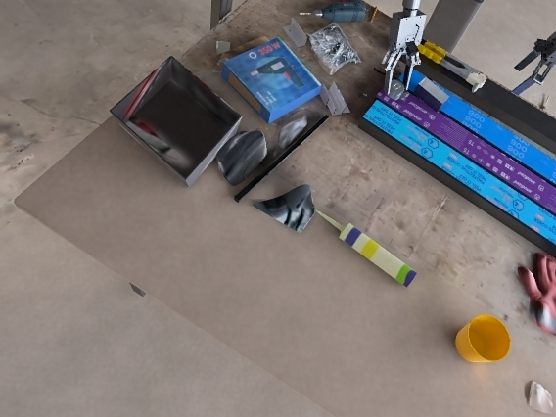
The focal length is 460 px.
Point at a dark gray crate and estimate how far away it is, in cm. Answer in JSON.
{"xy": [178, 96], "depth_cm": 126.8}
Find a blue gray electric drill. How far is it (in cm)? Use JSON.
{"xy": [343, 11], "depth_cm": 150.6}
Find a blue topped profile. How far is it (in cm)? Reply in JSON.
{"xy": [518, 147], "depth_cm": 142.1}
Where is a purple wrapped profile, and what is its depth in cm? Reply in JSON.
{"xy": [491, 162], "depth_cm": 136.8}
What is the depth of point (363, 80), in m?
1.456
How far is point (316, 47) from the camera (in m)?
1.454
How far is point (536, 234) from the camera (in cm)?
128.9
